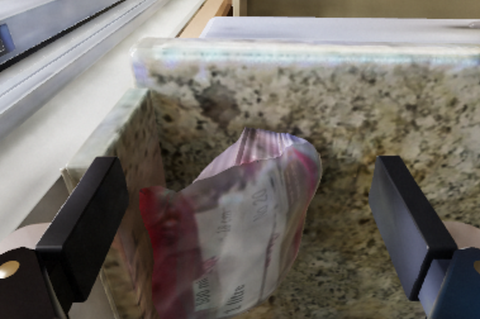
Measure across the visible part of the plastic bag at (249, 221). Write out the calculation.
Real size ≈ 15.0 cm
Edge pixels: (152, 279), (320, 180)
Size in the image = √((320 - 152)² + (279 - 180)²) = 195 px
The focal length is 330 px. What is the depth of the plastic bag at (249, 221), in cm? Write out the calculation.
Distance = focal length × real size / size in the image = 330 × 15.0 / 195 = 25.4 cm
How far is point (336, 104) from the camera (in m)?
0.270
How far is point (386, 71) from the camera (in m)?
0.253
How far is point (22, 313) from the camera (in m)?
0.060
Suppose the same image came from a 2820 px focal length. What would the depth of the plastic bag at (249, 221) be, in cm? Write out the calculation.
Distance = focal length × real size / size in the image = 2820 × 15.0 / 195 = 216.9 cm
